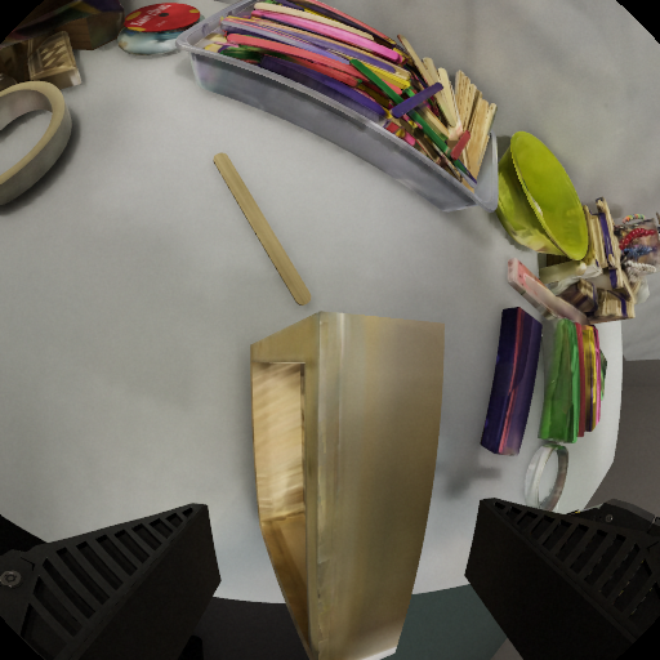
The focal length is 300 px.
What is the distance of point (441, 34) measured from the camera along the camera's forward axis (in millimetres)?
157

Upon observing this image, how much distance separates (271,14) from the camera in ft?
0.401

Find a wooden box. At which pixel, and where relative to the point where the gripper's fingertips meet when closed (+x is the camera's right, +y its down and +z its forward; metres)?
(379,449), offset (0.006, -0.035, -0.014)

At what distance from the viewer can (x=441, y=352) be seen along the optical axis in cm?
6.0

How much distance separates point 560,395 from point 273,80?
1.164 ft

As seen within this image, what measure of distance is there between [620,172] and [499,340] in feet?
0.841

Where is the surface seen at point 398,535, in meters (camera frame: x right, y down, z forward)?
(0.016, 0.047, 0.057)

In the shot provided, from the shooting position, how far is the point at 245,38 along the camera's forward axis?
11.2 centimetres

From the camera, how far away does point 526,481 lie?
9.23 inches

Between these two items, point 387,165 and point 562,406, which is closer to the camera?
point 387,165

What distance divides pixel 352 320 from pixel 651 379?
1944mm

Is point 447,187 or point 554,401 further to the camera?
point 554,401

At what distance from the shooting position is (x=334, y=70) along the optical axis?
136 mm

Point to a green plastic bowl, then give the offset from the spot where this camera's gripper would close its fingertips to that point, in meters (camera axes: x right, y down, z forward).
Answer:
(557, 205), offset (0.248, -0.196, 0.178)

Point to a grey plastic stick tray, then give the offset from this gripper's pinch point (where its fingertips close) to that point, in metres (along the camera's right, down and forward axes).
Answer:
(404, 156), offset (0.045, -0.173, 0.105)

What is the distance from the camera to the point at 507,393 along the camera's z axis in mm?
203

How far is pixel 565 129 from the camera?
0.186 meters

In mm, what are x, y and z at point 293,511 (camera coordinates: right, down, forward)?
(-20, 100, 145)

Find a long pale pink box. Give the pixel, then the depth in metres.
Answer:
[522, 277], 0.236 metres

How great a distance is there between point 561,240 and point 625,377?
1636 mm
